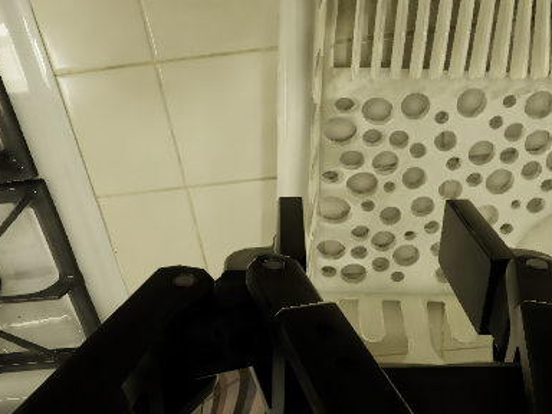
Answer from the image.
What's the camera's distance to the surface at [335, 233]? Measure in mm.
Around 513 mm

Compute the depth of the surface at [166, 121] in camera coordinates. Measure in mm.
Around 484 mm

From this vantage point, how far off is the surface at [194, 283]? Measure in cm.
Around 11.8 cm

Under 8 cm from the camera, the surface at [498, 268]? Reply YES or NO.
NO

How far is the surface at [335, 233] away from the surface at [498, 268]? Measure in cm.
Around 38.0 cm

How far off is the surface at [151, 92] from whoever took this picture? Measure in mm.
Around 472 mm

